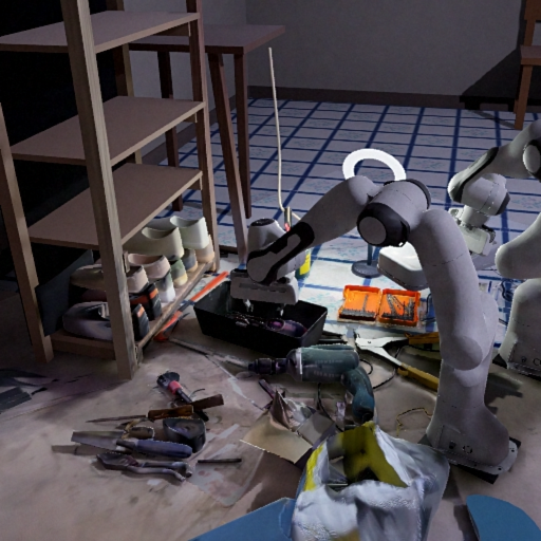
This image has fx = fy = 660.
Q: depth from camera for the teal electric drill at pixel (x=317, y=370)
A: 1.87 meters.
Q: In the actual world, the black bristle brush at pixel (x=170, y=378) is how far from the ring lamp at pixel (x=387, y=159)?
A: 1.04 meters.
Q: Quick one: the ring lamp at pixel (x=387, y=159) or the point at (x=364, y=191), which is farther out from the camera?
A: The ring lamp at pixel (x=387, y=159).
